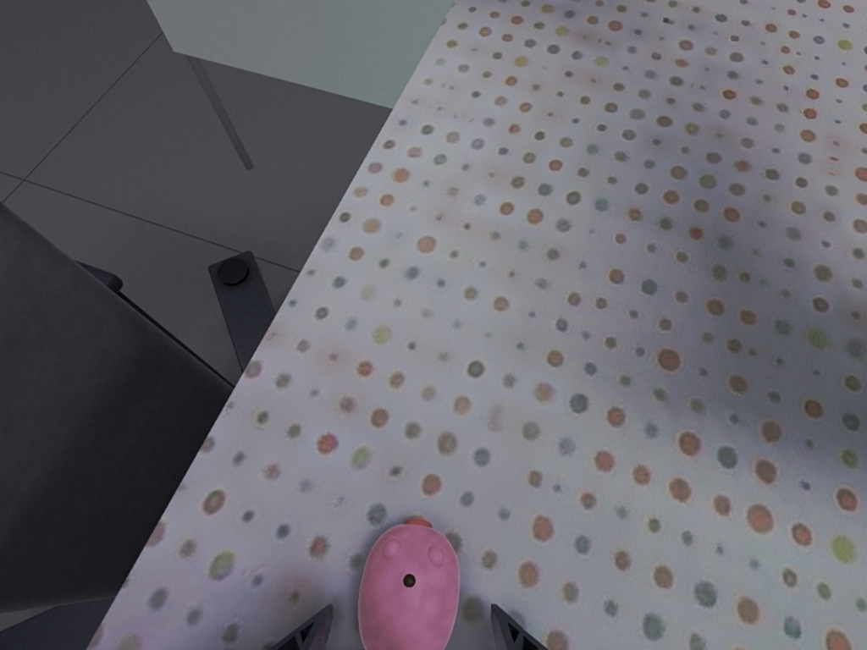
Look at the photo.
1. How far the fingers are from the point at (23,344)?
14.4cm
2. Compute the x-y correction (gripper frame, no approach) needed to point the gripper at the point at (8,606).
Left 14.9cm, down 2.2cm
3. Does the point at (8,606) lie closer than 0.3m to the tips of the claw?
Yep
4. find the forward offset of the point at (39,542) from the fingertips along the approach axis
3.4cm
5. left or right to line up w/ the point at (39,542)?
Left
